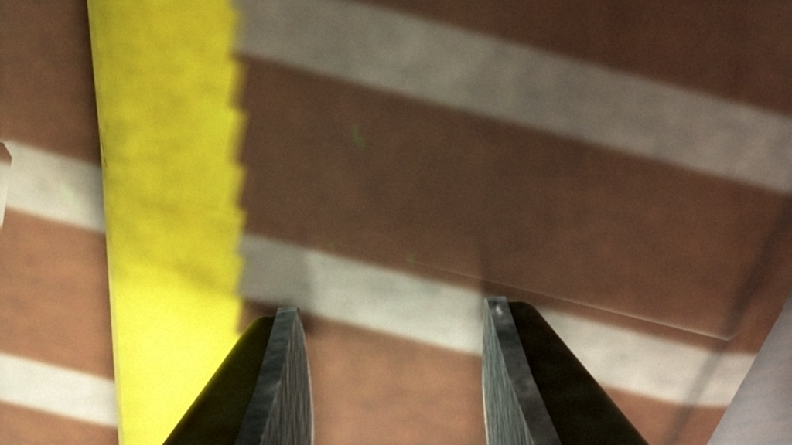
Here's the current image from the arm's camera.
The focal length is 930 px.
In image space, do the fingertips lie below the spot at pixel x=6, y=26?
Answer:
Yes
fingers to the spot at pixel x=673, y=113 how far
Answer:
1.4 inches
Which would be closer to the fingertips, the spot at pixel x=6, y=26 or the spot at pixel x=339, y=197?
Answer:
The spot at pixel x=339, y=197
